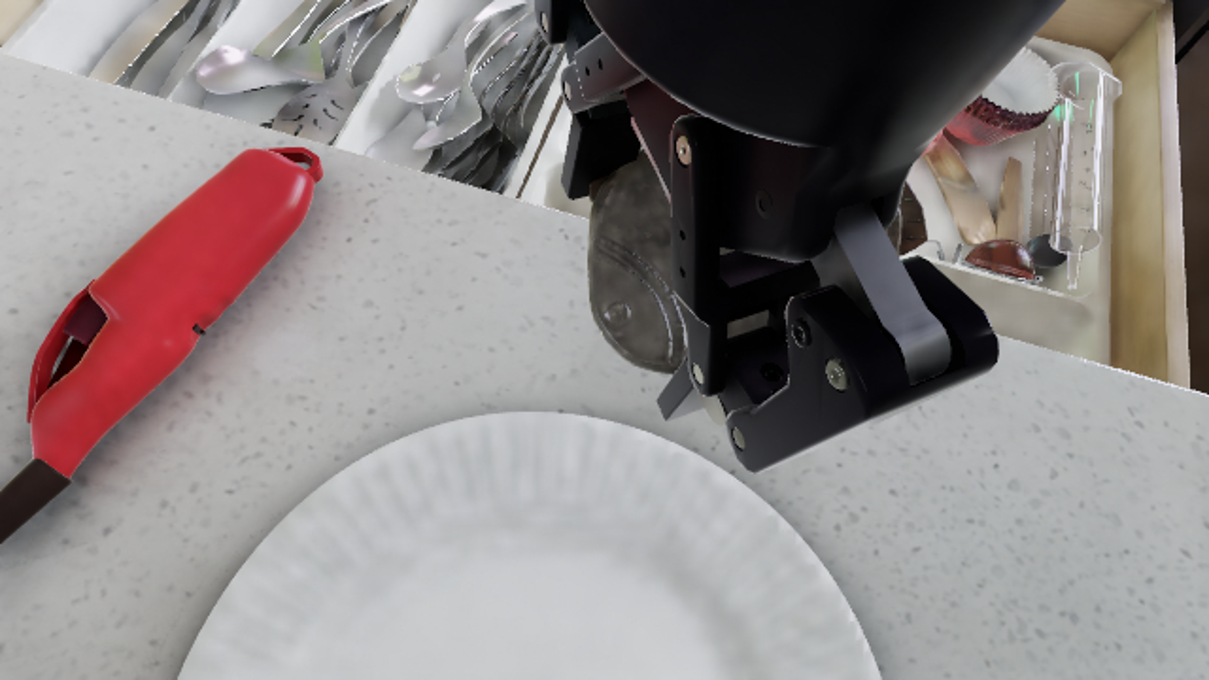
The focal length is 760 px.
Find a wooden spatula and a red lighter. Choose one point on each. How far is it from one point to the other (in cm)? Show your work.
Wooden spatula: pixel (1013, 214), depth ≈ 54.1 cm
Red lighter: pixel (165, 289), depth ≈ 28.3 cm
Difference across the image ≈ 46.0 cm
Depth difference = 54.1 - 28.3 = 25.8 cm
Total distance = √(difference across the image² + depth difference²) = √(46.0² + 25.8²) = 52.7 cm
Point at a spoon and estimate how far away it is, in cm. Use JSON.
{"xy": [414, 76], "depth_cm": 53.6}
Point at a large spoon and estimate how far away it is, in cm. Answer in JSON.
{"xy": [274, 36], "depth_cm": 53.4}
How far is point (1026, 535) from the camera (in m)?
0.28
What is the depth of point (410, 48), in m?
0.55
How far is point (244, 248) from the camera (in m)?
0.30
